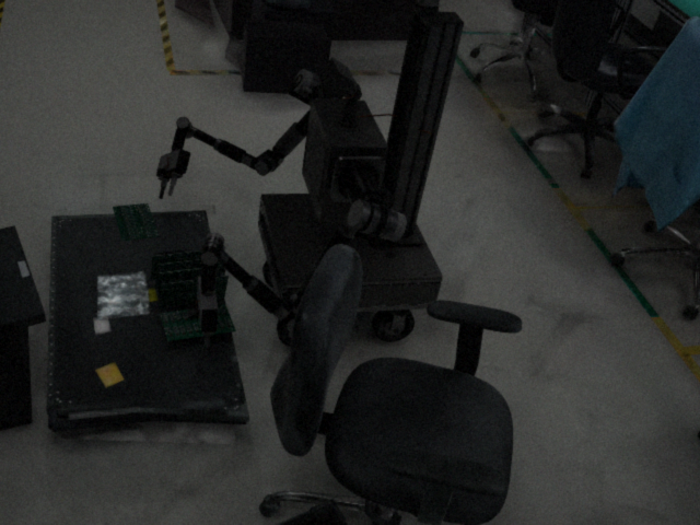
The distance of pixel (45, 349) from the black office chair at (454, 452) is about 1.47 m.
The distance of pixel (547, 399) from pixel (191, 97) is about 2.42 m.
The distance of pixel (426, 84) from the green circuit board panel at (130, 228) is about 1.26 m.
